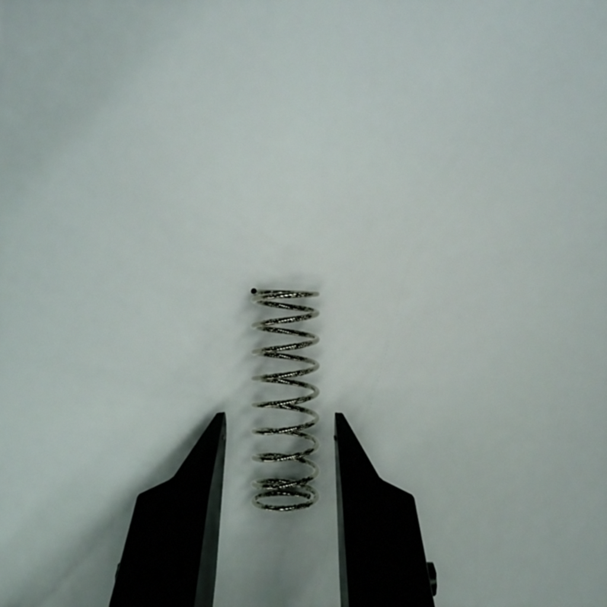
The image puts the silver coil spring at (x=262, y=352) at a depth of 15.0 cm.
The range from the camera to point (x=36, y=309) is 15.6 cm.
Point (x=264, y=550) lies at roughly 16.3 cm from the camera.
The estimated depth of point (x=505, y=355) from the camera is 17.2 cm.
